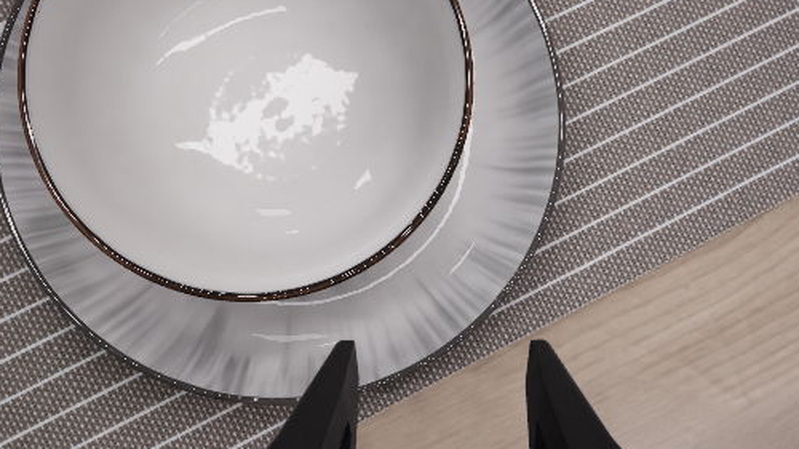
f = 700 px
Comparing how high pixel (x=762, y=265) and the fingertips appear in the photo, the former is higher.
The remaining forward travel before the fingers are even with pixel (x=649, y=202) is 12.1cm.
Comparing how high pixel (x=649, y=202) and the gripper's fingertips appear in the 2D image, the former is higher.
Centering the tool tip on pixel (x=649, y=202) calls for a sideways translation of 7.9cm to the right.
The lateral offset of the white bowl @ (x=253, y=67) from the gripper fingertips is 6.3cm to the left.
